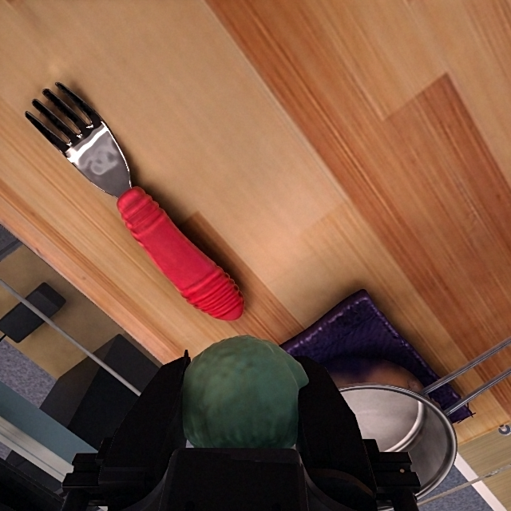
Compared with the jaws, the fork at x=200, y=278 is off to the left.
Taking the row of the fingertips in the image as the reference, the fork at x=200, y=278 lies above it.
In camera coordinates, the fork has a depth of 0.191 m.
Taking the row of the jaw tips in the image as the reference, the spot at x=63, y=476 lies below it.
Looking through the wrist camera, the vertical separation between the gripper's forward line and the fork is 0.020 m up.
